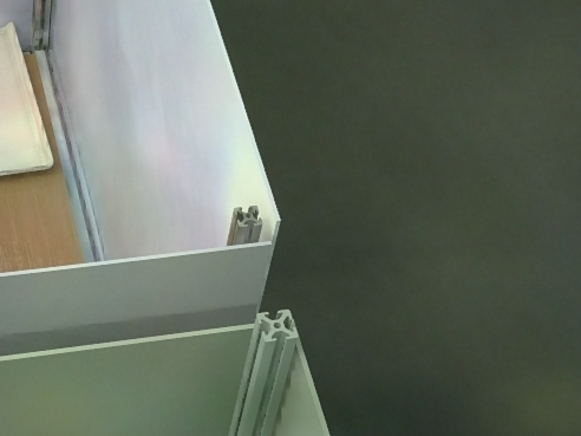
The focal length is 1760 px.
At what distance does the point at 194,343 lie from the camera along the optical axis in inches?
80.56

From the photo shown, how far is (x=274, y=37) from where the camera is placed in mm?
4724

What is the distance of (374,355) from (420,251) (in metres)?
0.345

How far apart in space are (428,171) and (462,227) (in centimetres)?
18.9

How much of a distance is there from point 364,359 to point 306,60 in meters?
0.952

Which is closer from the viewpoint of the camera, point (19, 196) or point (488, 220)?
point (19, 196)

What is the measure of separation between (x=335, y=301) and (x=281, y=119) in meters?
0.579

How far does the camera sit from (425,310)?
4.230 m

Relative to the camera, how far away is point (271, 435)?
220.5 centimetres

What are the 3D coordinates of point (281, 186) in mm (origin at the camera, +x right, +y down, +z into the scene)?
(-22, -80, 4404)

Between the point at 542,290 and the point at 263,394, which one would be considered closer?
the point at 263,394

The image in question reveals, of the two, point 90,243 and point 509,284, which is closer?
point 90,243

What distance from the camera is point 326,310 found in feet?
13.731

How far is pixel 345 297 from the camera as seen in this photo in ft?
13.838

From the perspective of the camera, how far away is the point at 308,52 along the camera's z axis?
4708mm

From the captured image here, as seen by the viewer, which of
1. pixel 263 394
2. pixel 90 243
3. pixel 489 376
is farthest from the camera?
pixel 489 376

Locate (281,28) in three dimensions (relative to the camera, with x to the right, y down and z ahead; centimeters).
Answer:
(-2.4, -50.8, 474.8)

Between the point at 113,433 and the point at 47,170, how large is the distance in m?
1.256

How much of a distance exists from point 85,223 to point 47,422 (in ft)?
3.990

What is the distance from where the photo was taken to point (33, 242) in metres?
3.229

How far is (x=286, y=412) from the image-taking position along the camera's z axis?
2.123m

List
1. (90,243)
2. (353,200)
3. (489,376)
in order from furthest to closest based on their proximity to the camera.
(353,200)
(489,376)
(90,243)

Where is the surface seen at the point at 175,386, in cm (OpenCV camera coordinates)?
(-13.8, 20.2, 211.2)
